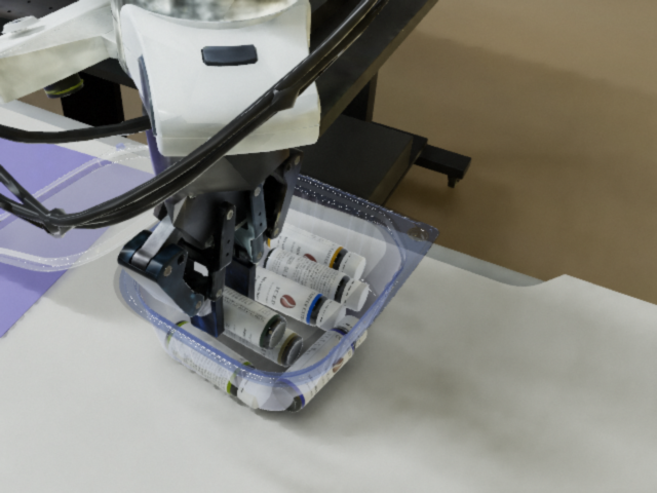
In the actual world, the surface at (29, 288) is how far from the green banded bottle @ (231, 390)? (in centimetres) 18.3
In the actual world, the surface at (464, 126) is how far from the surface at (582, 270)? (in centimetres) 63.1
In the actual world, the surface at (549, 175) is how far from the surface at (447, 305)? (in centimetres) 151.6
In the actual world, the surface at (520, 321) is how far from the surface at (349, 454)? (in centimetres) 17.4
